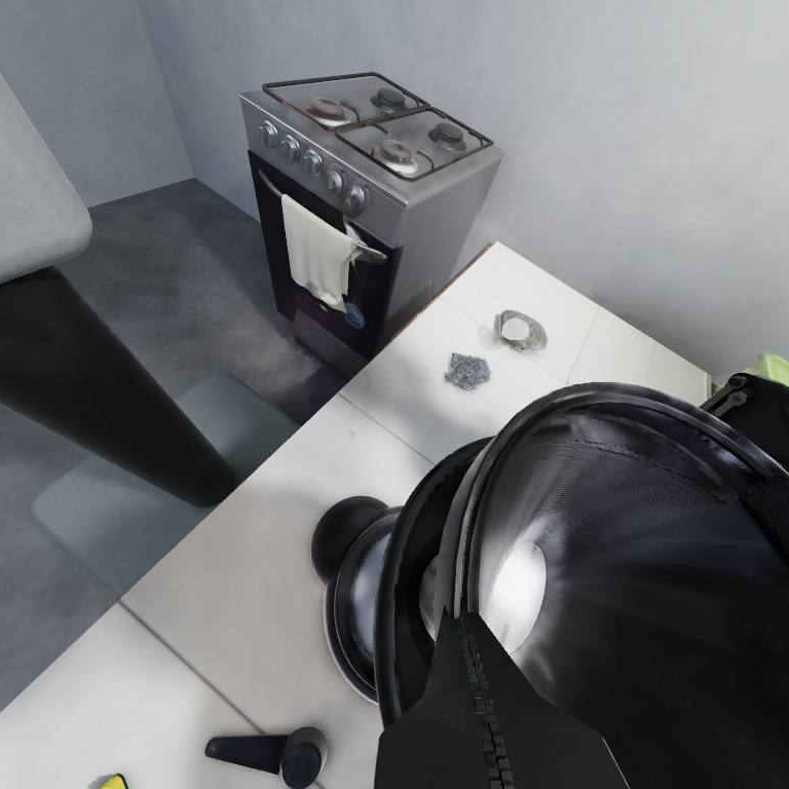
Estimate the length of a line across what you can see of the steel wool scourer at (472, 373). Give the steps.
True size ~ 7.3 cm
Endpoints: (449, 363), (488, 380)
Size in the image = sqrt((488 - 449)**2 + (380 - 363)**2) = 43 px
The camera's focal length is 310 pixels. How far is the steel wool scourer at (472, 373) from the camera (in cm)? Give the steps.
Depth = focal length * true size / size in the image = 310 * 7.3 / 43 = 52.6 cm
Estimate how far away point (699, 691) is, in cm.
10.4
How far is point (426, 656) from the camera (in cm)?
17.5
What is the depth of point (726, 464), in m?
0.112
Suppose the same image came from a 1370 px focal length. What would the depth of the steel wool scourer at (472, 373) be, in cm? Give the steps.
Depth = focal length * true size / size in the image = 1370 * 7.3 / 43 = 232.6 cm
